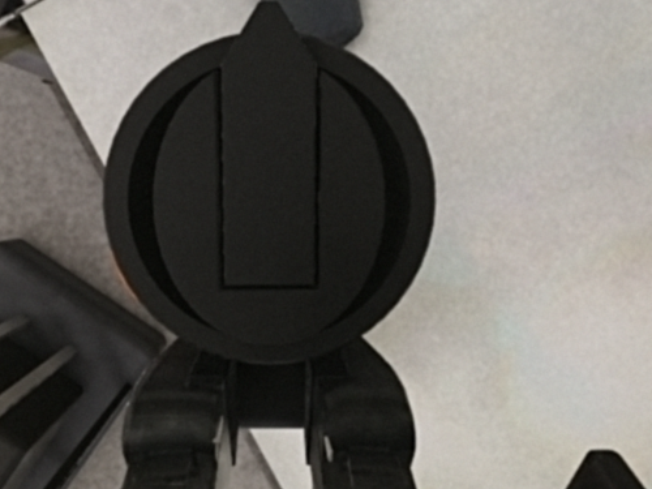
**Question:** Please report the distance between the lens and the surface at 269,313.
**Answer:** 9.2 cm

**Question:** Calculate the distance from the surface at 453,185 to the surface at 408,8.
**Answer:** 14.4 cm

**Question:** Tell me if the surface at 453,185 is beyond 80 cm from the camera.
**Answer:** no

